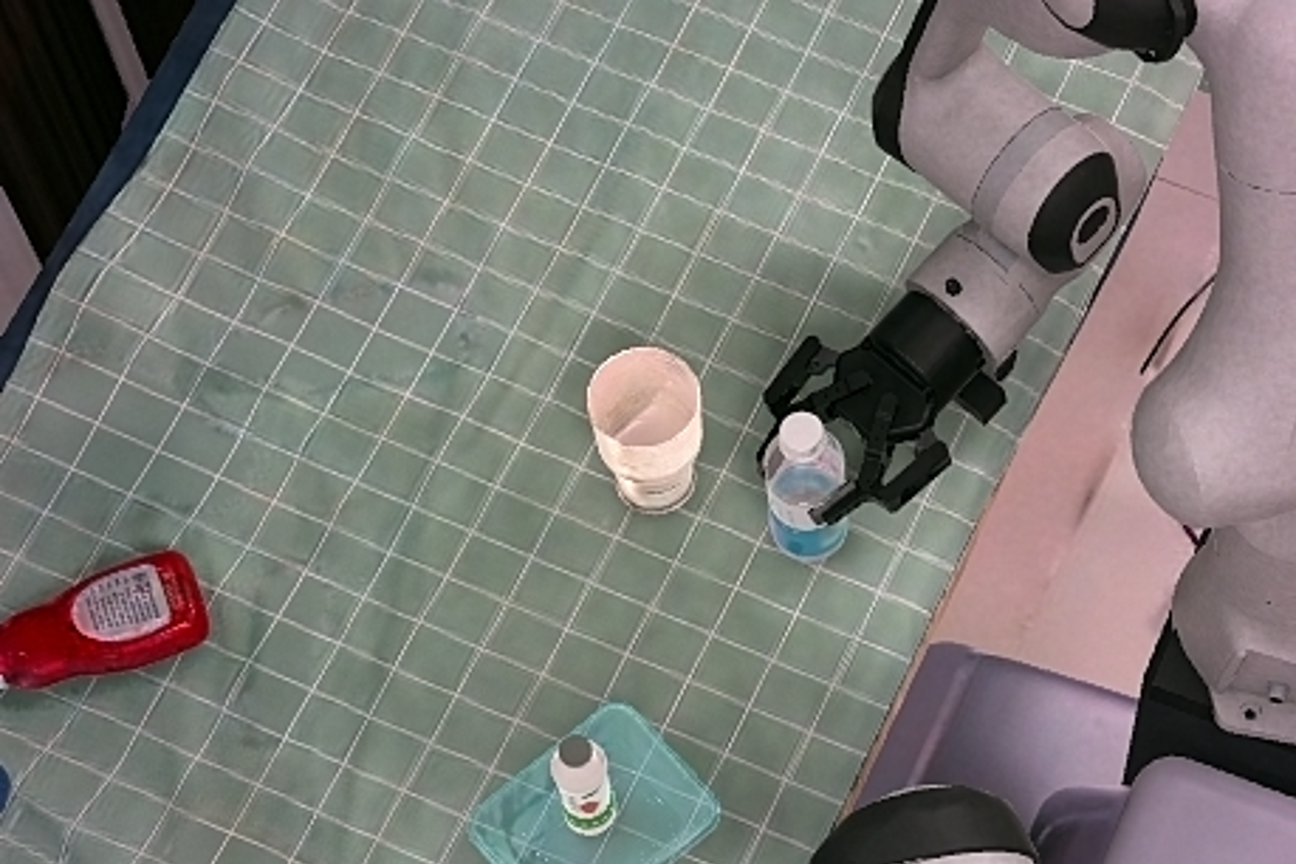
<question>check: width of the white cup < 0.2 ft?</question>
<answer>nope</answer>
